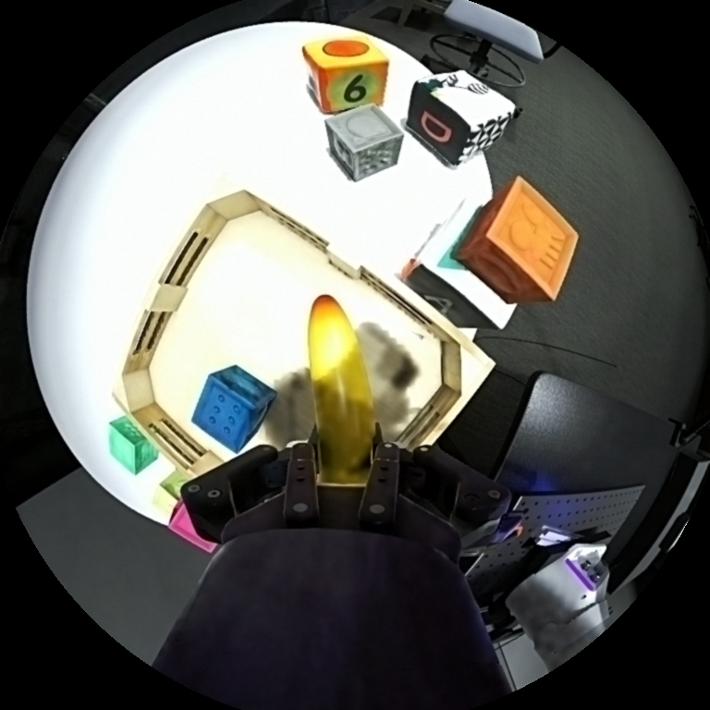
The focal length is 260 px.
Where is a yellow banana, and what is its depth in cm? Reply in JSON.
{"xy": [352, 448], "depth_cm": 13.8}
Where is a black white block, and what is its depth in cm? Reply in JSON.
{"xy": [456, 292], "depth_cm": 16.3}
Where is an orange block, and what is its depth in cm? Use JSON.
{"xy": [501, 257], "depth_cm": 11.9}
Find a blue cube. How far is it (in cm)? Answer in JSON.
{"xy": [236, 407], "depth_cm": 19.8}
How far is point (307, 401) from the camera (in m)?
0.249
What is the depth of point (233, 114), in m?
0.209
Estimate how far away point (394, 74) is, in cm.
19.9
